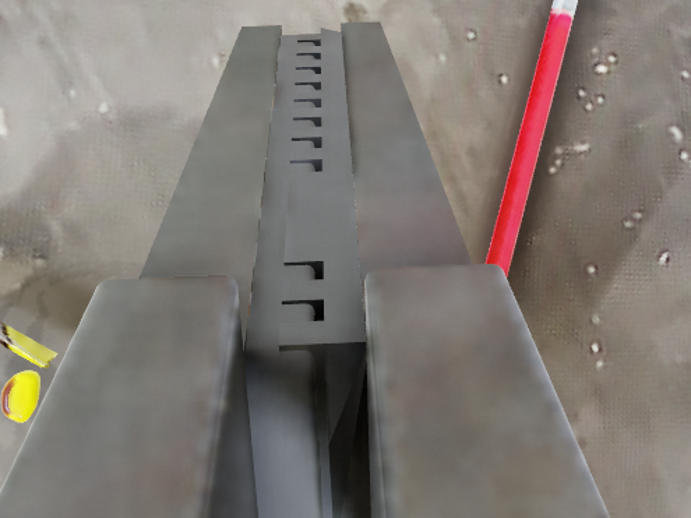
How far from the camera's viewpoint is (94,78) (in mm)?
285

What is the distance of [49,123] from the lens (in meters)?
0.282

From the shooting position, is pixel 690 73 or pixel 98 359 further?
pixel 690 73

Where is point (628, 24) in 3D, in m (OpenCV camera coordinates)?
(0.086, -0.071, 0.321)

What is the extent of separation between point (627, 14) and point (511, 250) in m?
0.084

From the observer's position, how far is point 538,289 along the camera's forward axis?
309mm

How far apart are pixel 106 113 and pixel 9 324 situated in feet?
0.200

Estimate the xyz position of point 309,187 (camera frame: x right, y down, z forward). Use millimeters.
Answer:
(-2, -4, 62)

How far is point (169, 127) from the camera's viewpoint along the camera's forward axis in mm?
289

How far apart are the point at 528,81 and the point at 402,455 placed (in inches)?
11.44

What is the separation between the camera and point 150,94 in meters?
0.288

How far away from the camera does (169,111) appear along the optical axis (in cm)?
28.9

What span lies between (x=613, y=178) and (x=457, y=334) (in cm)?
28.9

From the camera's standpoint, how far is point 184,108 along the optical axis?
290 millimetres

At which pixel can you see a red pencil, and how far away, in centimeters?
(525, 158), 30.4 centimeters

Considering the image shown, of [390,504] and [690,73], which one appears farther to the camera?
[690,73]

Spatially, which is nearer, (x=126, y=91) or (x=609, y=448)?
(x=126, y=91)

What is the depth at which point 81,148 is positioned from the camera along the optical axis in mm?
283
